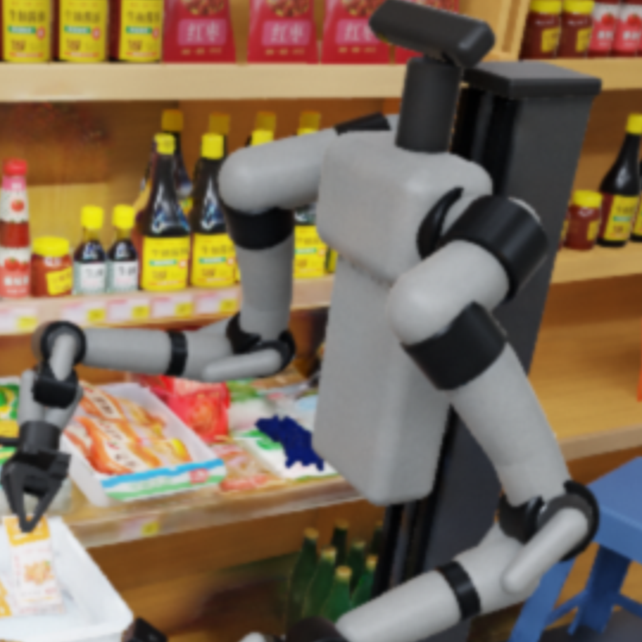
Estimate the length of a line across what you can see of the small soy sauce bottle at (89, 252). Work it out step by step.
Actual size ≈ 13.0 cm
Edges: (89, 206), (89, 294)
Size in pixels = 294 - 206 = 88 px
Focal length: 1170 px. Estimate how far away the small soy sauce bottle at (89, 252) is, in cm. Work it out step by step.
Distance = focal length × actual size / size in pixels = 1170 × 13.0 / 88 = 172.8 cm
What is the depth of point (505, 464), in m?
1.192
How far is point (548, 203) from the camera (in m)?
1.325
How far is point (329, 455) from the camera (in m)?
1.473
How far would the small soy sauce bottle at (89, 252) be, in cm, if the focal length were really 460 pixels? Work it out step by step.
Distance = focal length × actual size / size in pixels = 460 × 13.0 / 88 = 68.0 cm
